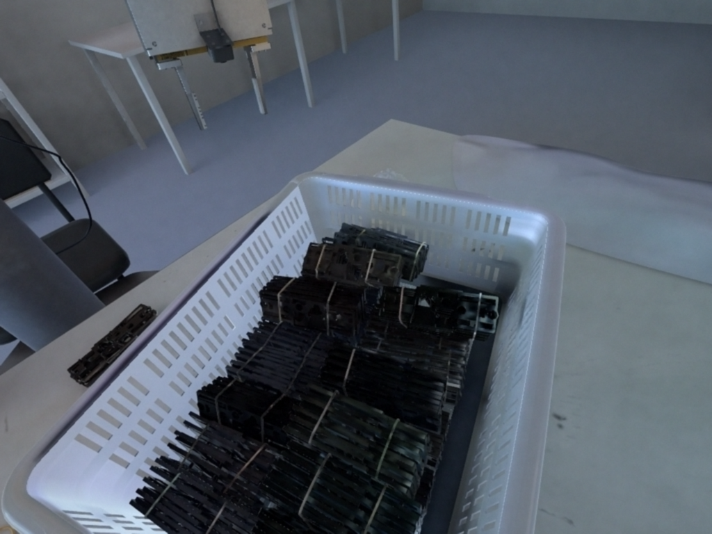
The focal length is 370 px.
Where along the depth axis is the white plastic basket seen at 40,478, counting from the camera?
[A] 7.4 inches
[B] 11.8 inches
=> B
does the black strip bundles seen at 192,503 exceed 30 inches in distance from the camera
[A] No
[B] Yes
=> A
If I drew a straight line from the black strip bundles seen at 192,503 to the white plastic basket seen at 40,478, how long would it be?
[A] 2.4 inches
[B] 4.9 inches
=> B
The spot at pixel 551,332 vs the spot at pixel 216,269, which is nearer the lens?
[A] the spot at pixel 551,332
[B] the spot at pixel 216,269
=> A
